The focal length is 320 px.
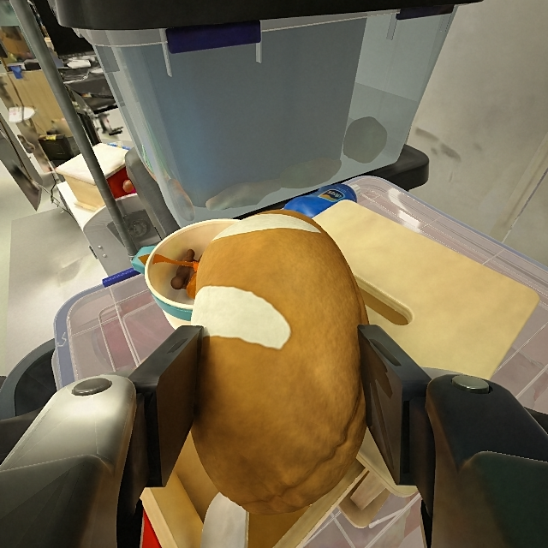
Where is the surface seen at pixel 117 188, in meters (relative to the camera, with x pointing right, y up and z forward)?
(-0.421, 0.230, 0.860)

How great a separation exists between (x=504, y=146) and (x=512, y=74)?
195 millimetres

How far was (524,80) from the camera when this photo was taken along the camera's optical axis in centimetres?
87.4

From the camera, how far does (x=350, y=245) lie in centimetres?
22.4

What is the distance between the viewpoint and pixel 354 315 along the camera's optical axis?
0.301 feet

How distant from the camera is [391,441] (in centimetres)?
6.3

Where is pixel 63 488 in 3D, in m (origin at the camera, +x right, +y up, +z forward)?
(-0.016, -0.017, 0.025)

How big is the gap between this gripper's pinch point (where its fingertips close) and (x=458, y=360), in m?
0.114

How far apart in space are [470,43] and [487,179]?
406 millimetres

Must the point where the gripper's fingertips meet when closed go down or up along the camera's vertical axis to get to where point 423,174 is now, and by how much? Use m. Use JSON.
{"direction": "up", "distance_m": 0.227}

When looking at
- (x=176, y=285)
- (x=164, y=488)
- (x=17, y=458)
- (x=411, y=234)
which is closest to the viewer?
(x=17, y=458)

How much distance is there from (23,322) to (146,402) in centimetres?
199.7

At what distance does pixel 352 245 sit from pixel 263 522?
0.186m

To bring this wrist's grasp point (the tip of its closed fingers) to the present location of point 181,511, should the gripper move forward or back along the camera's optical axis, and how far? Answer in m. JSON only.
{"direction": "forward", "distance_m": 0.070}

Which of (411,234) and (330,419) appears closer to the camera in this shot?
(330,419)

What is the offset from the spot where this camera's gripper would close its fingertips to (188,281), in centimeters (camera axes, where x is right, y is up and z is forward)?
(-8.8, 1.7, 22.6)

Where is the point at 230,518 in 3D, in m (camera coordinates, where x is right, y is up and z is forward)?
(-0.020, -0.113, 0.147)

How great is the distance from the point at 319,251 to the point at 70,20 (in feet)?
1.123

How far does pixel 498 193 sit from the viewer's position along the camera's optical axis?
104.9cm

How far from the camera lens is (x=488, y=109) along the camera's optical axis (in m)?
0.973

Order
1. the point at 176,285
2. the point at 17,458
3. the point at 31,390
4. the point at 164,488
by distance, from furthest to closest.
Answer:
the point at 31,390 → the point at 176,285 → the point at 164,488 → the point at 17,458

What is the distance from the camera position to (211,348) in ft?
0.280

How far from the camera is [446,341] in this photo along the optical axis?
0.169m

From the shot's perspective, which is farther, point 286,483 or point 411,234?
point 411,234

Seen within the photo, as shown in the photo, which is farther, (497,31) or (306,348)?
(497,31)

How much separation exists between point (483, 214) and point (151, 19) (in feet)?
3.900

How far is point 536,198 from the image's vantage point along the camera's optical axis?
0.966m
